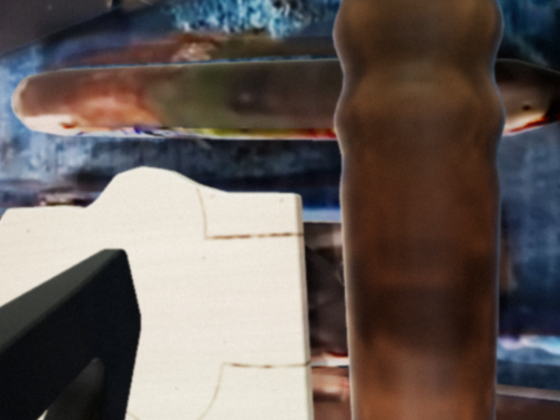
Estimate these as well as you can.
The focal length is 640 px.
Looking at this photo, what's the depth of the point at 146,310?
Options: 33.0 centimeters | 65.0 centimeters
33.0 centimeters
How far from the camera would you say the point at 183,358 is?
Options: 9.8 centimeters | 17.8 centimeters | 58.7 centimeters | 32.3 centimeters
32.3 centimeters
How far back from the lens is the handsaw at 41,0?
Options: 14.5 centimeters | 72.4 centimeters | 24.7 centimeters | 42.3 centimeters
42.3 centimeters
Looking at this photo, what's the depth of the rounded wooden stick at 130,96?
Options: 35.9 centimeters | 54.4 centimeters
35.9 centimeters
